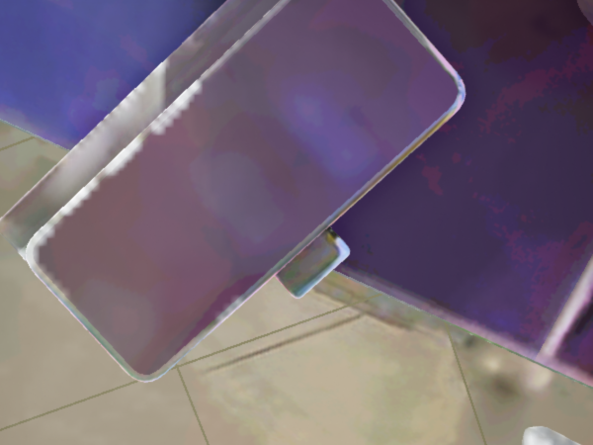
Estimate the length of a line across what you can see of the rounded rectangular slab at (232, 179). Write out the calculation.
Actual size ~ 16.5 cm
Opposite edges: (82, 325), (405, 14)
Size in the image = sqrt((405 - 82)**2 + (325 - 14)**2) = 448 px
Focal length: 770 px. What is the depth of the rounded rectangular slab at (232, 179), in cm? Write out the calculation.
Depth = focal length * actual size / size in the image = 770 * 16.5 / 448 = 28.4 cm
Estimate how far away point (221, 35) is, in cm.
28.8
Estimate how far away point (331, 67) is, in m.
0.278
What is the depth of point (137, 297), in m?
0.291
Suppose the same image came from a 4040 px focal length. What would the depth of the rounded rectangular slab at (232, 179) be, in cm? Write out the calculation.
Depth = focal length * actual size / size in the image = 4040 * 16.5 / 448 = 148.8 cm
